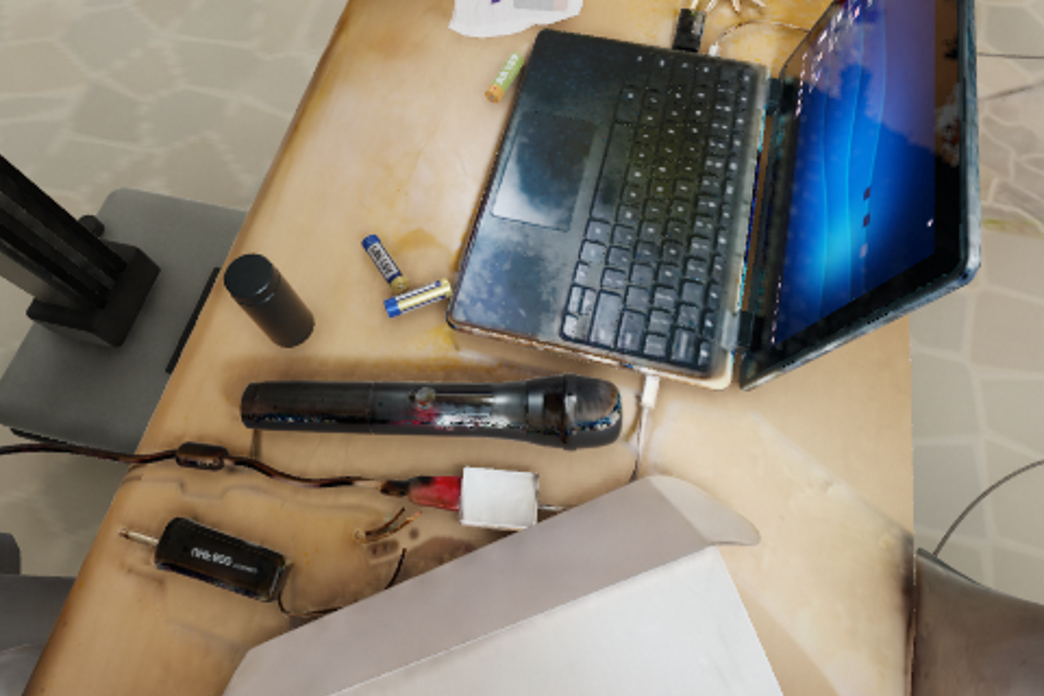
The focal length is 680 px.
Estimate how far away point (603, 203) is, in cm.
53.0
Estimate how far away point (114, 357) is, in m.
1.139
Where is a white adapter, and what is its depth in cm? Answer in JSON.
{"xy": [510, 501], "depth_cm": 43.1}
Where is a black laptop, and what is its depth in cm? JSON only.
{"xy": [610, 283], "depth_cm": 49.9}
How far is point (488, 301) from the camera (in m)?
0.497
